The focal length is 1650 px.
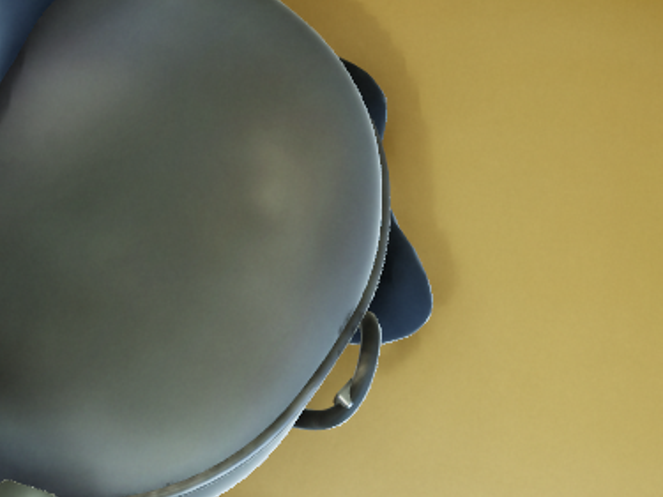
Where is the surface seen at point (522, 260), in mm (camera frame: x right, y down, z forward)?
(87, 6, 750)

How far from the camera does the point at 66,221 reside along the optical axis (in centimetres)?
62.1

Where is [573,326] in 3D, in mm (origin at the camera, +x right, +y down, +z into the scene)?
(109, 35, 744)

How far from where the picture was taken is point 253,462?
60.8 centimetres

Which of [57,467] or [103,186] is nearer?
[57,467]

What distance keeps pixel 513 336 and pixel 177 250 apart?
189 mm

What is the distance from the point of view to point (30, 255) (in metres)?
0.616

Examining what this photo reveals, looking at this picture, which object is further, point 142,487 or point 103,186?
point 103,186

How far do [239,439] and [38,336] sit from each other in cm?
8.2

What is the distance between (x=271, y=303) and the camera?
1.996 ft

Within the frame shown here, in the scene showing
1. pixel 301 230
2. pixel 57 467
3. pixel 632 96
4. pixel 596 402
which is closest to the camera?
pixel 57 467

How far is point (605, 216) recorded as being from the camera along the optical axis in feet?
2.507

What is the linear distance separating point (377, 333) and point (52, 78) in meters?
0.160

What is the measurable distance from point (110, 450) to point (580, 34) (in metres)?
0.337

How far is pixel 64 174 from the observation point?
629mm

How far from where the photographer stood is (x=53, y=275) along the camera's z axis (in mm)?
612

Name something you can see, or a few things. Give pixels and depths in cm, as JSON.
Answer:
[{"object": "dark hard case", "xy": [144, 331], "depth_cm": 60.2}]

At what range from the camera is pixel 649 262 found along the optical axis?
29.95 inches
